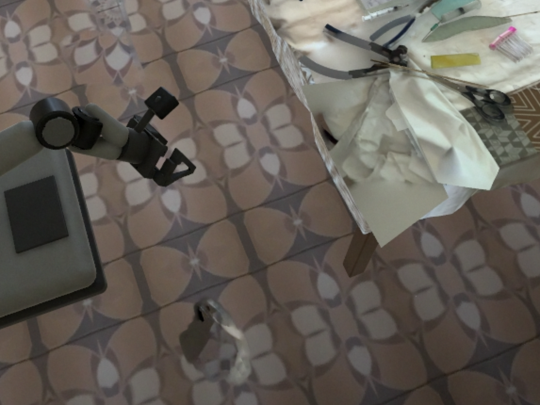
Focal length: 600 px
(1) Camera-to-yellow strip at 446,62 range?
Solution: 1165 mm, roughly.
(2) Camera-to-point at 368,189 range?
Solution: 1066 mm, roughly.
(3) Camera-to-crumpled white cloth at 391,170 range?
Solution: 1075 mm, roughly.
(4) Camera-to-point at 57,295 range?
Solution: 1603 mm, roughly.
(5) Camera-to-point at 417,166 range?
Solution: 1083 mm, roughly.
